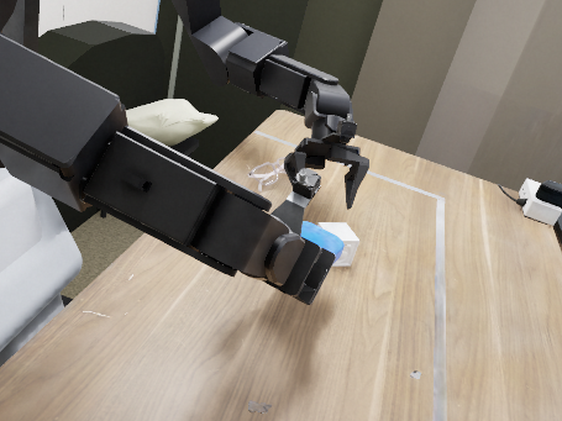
Between the clear glasses @ (264, 173) and the surface at (300, 377), how far is it, in m?
Answer: approximately 0.50 meters
depth from camera for the clear glasses @ (264, 173)
Report lengths in m.
Answer: approximately 1.11 meters
Say which is more distant from the camera: the surface at (152, 396) or the white power strip @ (537, 214).
Answer: the white power strip @ (537, 214)
